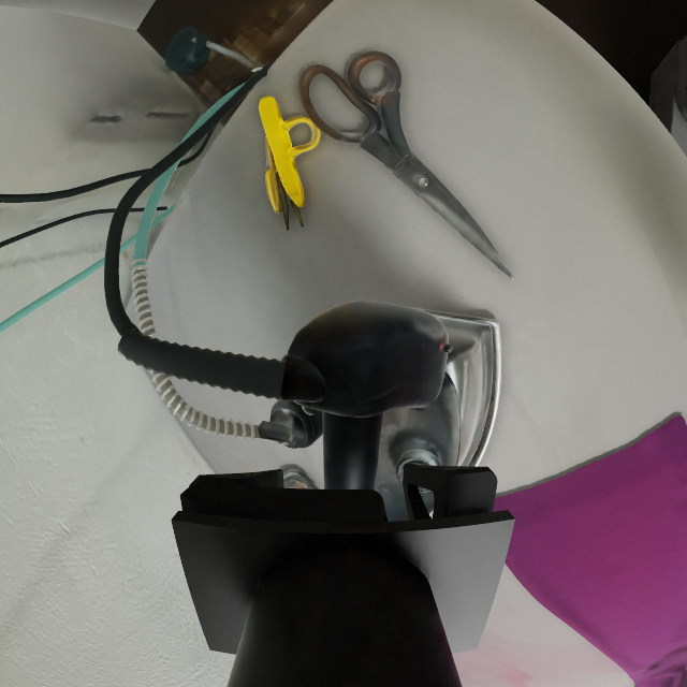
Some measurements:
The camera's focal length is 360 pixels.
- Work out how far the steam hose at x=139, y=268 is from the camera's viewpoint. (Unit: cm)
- Approximately 17.0 centimeters.
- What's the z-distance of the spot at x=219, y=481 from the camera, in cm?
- Approximately 11.7 centimeters.
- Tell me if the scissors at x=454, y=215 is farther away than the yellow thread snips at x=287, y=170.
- No.
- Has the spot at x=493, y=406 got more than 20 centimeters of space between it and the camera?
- Yes.
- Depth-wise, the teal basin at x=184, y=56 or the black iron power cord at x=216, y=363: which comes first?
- The black iron power cord.
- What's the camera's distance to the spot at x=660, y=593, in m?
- Approximately 0.204 meters.
